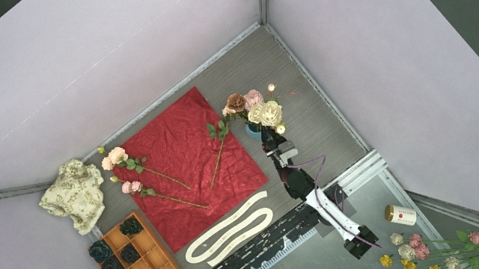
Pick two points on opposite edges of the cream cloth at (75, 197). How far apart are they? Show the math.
Real span ≈ 25.3 cm
Edge pixels: (64, 217), (95, 165)
Span in pixels = √((95 − 64)² + (217 − 165)²) = 61 px
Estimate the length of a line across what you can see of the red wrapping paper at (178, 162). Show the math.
Real span ≈ 52.0 cm
Edge pixels: (148, 123), (222, 217)
Span in pixels = √((222 − 148)² + (217 − 123)²) = 120 px
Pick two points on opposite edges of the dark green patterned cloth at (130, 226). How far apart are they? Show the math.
Real span ≈ 8.7 cm
Edge pixels: (122, 233), (138, 221)
Span in pixels = √((138 − 122)² + (233 − 221)²) = 20 px
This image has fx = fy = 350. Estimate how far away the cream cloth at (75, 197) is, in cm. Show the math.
Depth = focal length × real span ÷ span in pixels = 350 × 25.3 ÷ 61 = 145.2 cm
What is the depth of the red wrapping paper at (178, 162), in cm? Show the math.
Depth = focal length × real span ÷ span in pixels = 350 × 52.0 ÷ 120 = 151.7 cm
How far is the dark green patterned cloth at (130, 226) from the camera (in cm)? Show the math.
Depth = focal length × real span ÷ span in pixels = 350 × 8.7 ÷ 20 = 152.2 cm
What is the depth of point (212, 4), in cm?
112.5
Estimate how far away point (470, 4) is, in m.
2.178
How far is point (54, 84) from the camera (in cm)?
92.0
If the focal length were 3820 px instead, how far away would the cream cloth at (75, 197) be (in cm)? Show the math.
Depth = focal length × real span ÷ span in pixels = 3820 × 25.3 ÷ 61 = 1584.4 cm
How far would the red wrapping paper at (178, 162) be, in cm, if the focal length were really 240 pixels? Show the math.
Depth = focal length × real span ÷ span in pixels = 240 × 52.0 ÷ 120 = 104.0 cm
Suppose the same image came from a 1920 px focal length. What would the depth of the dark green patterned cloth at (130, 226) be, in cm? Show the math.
Depth = focal length × real span ÷ span in pixels = 1920 × 8.7 ÷ 20 = 835.2 cm
